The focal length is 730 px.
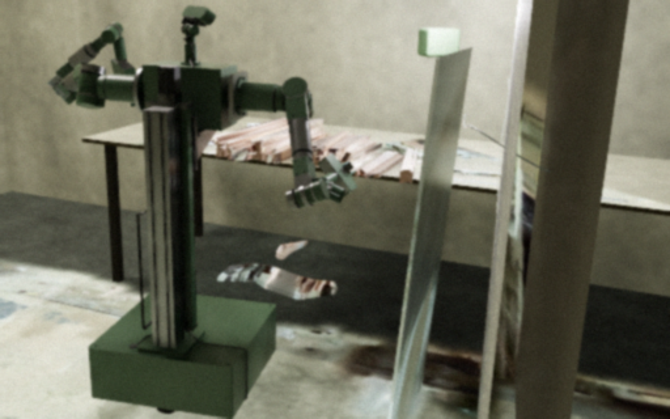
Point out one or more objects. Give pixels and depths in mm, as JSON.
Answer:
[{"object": "profile offcut", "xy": [302, 291], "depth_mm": 3126}, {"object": "long copper profile", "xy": [408, 173], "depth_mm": 2746}, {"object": "long flat panel", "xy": [444, 148], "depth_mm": 2221}]

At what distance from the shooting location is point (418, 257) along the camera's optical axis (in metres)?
2.155

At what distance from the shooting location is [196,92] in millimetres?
2376

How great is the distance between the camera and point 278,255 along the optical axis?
9.899ft

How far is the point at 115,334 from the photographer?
254.0 cm

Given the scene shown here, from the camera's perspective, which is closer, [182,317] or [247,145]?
[182,317]

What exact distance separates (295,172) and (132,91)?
0.663m

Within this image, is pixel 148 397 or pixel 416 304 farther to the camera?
pixel 148 397

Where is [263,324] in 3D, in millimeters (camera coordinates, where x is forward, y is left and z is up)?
(2664, 260, -417)

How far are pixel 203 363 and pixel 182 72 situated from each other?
944 mm

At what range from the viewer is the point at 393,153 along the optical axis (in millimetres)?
3111

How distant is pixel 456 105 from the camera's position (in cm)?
227.2

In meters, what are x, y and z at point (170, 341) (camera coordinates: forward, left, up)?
(2.421, 0.544, -0.436)

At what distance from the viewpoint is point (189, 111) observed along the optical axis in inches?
89.90

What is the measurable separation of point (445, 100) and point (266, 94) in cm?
60.9

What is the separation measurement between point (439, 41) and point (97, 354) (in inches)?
72.93

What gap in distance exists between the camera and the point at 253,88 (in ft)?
7.822

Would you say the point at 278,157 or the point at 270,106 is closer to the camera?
the point at 270,106
